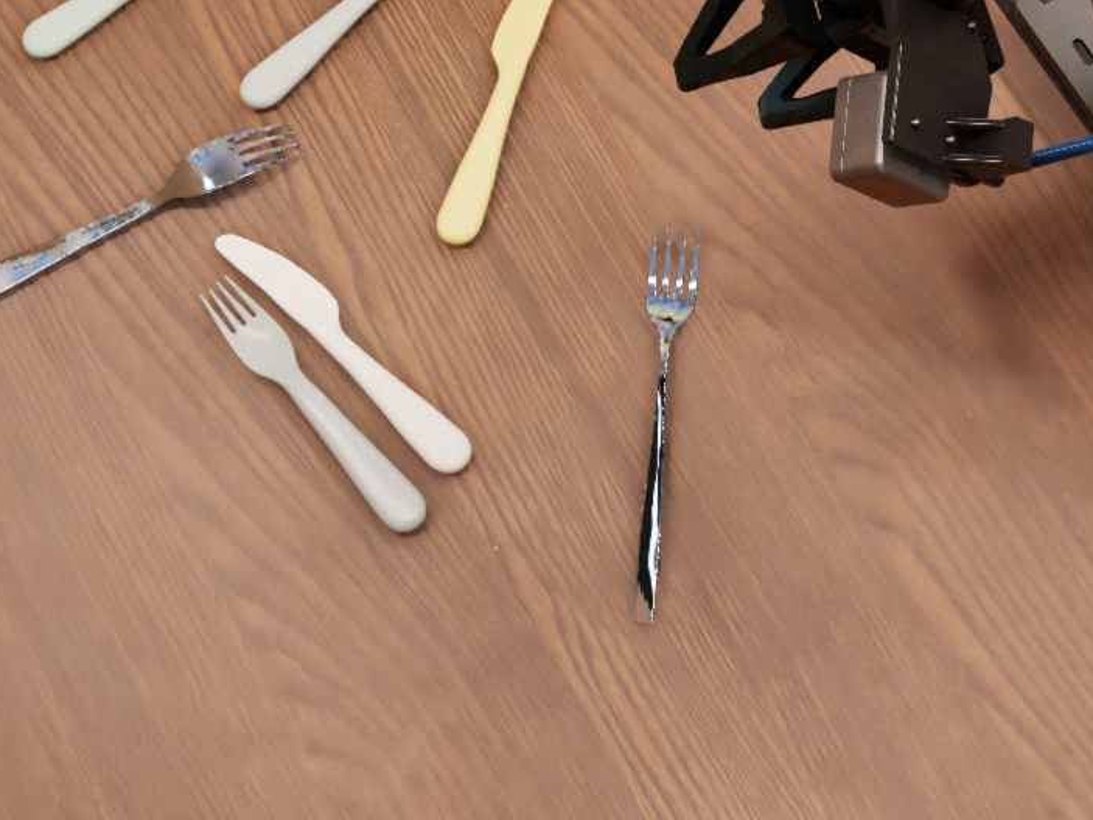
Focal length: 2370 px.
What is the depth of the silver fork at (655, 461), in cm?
116.7
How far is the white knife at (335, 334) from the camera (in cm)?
122.9
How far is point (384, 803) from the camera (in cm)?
109.1
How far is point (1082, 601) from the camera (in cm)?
112.1
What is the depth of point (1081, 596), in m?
1.122
